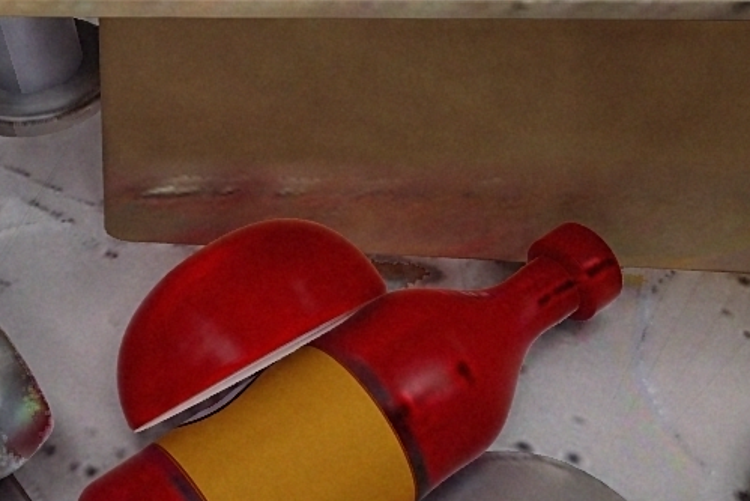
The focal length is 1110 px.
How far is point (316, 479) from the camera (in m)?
0.177
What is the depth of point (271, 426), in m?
0.180
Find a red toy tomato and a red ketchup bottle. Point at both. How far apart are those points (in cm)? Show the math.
Red toy tomato: pixel (283, 285), depth ≈ 19.1 cm
Red ketchup bottle: pixel (426, 388), depth ≈ 18.8 cm
Offset in the image plane ≈ 3.0 cm
Depth offset = 19.1 - 18.8 = 0.3 cm
Total distance = √(offset in the image plane² + depth offset²) = √(3.0² + 0.3²) = 3.0 cm
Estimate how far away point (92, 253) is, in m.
0.255
